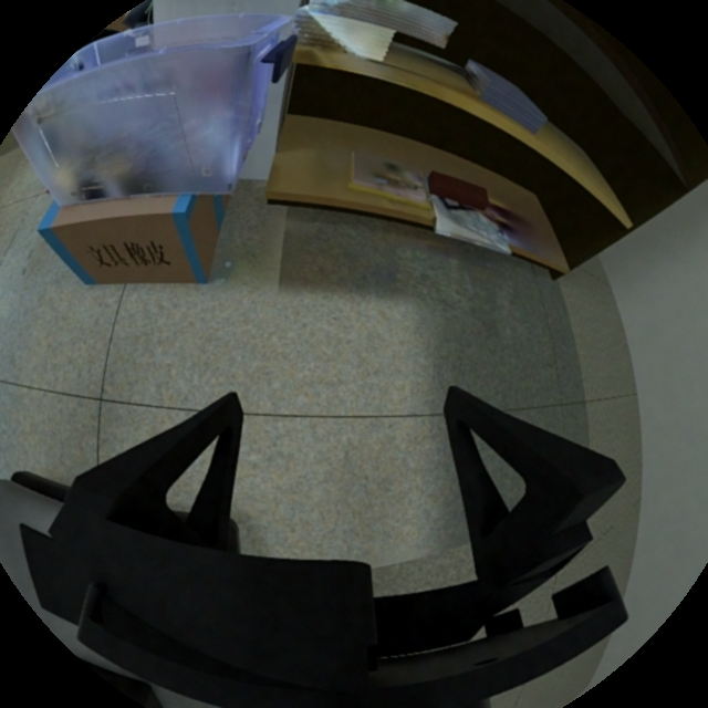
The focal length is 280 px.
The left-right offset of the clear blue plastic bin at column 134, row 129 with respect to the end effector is 9.8 inches to the left.
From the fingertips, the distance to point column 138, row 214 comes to 16.6 inches.
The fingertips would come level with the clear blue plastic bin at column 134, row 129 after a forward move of 8.9 inches.
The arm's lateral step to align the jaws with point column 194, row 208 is 9.0 inches to the left.
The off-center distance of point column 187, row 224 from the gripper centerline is 9.0 inches to the left.
